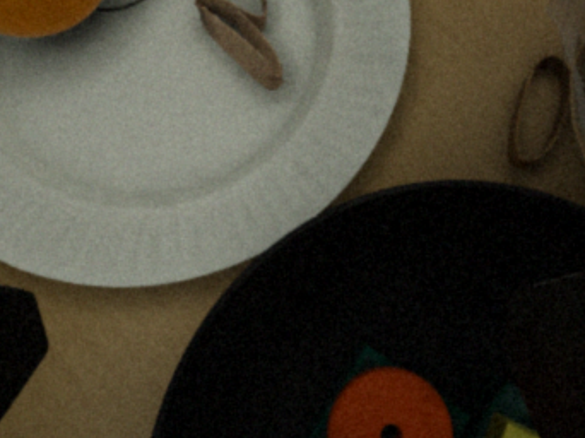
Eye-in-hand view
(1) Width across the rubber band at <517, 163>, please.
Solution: 0.8 inches
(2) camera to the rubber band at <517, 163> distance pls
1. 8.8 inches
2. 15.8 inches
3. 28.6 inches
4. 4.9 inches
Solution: 1
